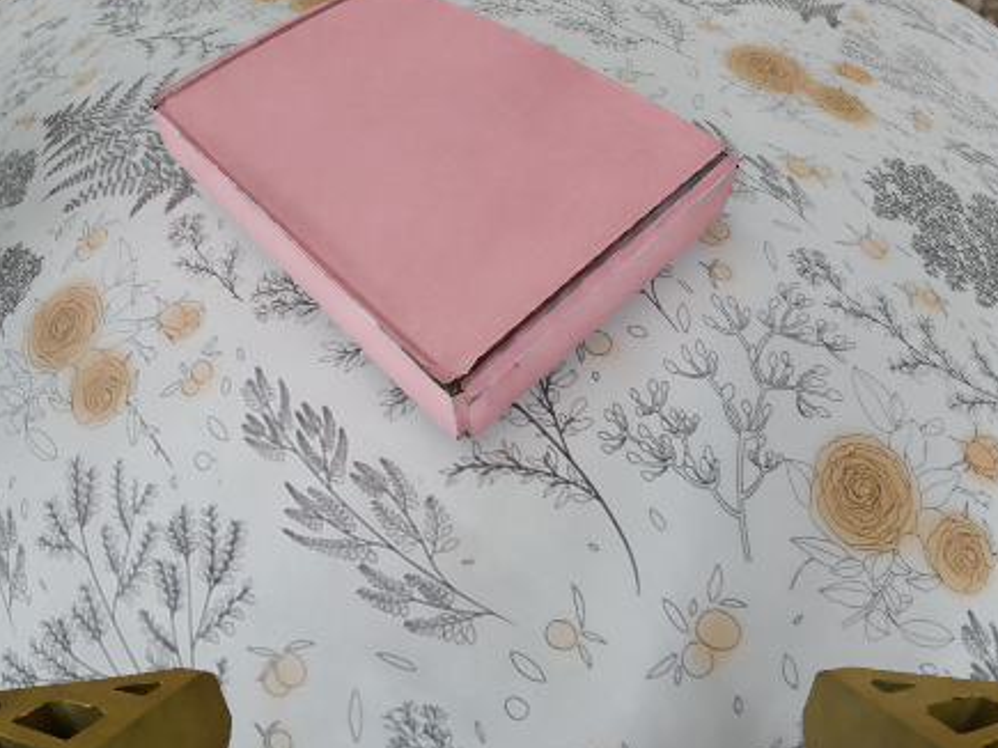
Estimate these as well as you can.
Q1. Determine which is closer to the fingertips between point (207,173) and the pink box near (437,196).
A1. the pink box near (437,196)

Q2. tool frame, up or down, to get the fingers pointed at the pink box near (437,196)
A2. up

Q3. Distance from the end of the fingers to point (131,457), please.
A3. roughly 0.158 metres

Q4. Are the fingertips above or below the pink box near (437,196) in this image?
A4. below

